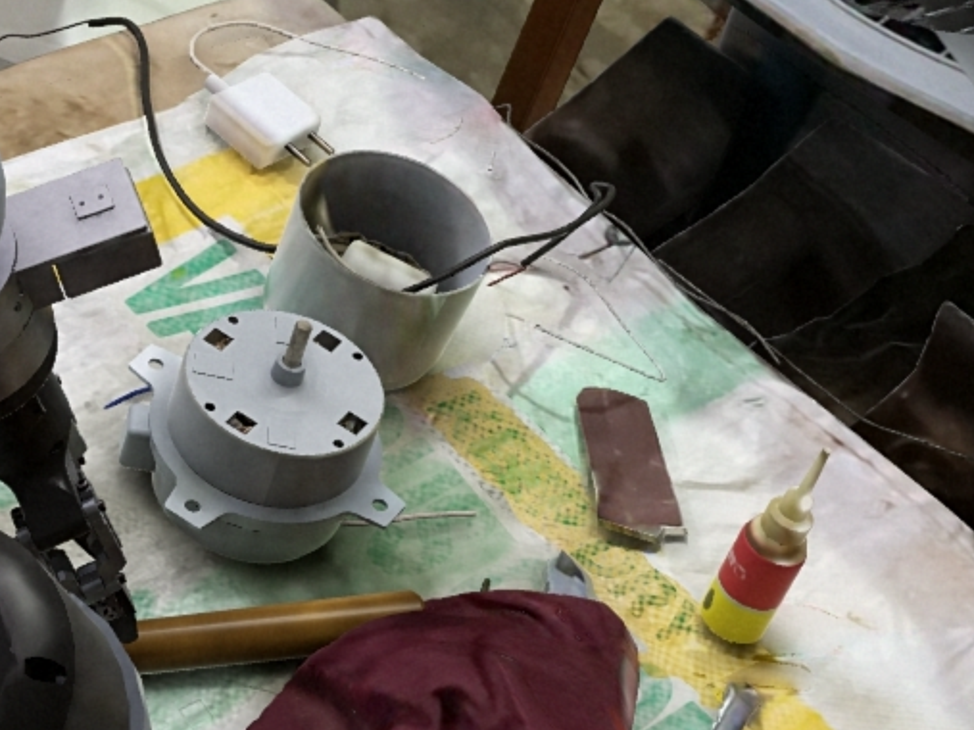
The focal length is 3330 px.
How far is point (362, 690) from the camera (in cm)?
157.9
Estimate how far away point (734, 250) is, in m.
2.072
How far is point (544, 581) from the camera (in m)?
1.711
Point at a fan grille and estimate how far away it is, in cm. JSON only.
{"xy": [946, 22], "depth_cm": 205.5}
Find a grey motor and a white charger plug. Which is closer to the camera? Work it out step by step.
Grey motor: pixel (298, 438), depth: about 161.5 cm
White charger plug: pixel (262, 112), depth: about 188.1 cm
Depths: 161.5 < 188.1
Closer: grey motor
